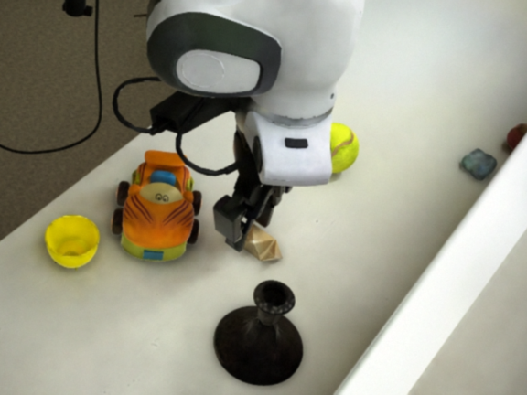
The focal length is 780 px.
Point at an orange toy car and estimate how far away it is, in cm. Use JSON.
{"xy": [160, 208], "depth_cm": 85.7}
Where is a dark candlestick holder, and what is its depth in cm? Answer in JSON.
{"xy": [265, 350], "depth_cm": 80.3}
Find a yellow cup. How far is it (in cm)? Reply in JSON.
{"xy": [57, 237], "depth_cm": 87.5}
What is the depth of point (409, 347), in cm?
51.3
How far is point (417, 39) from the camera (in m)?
1.22
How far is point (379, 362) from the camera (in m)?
0.50
